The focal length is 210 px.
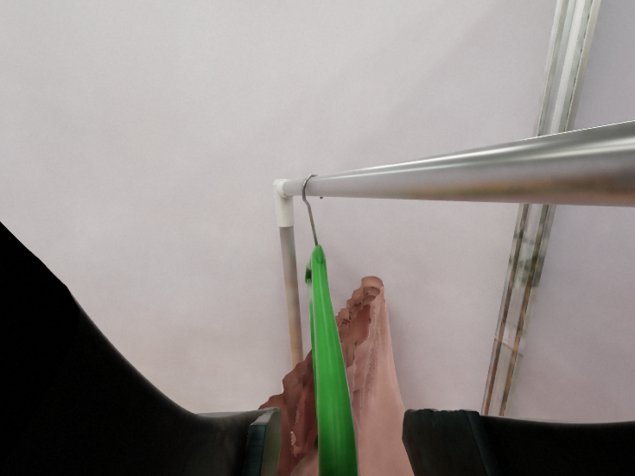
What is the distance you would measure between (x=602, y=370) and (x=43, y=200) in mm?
884

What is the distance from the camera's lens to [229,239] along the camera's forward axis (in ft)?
1.22

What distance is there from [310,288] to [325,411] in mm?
206

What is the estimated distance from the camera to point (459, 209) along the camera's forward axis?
34.8 cm

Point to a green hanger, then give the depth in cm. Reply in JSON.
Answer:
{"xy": [330, 354], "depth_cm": 9.2}

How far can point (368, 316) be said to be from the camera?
0.38 meters

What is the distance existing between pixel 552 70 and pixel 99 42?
67.6 cm

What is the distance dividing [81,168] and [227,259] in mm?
296

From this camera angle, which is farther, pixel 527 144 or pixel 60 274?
pixel 60 274

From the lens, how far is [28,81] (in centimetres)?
32.9

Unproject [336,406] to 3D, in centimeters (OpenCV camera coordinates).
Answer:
(0.6, 5.9, 7.5)

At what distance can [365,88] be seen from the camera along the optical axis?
0.32m

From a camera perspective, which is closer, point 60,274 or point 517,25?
point 517,25

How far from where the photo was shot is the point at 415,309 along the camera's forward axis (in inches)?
15.24

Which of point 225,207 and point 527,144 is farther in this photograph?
point 225,207

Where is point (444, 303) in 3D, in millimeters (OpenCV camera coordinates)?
(227, 118, 383)

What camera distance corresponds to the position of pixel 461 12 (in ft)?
0.96

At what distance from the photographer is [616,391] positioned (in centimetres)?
25.3

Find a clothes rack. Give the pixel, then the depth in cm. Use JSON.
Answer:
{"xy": [596, 172], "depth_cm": 3.9}
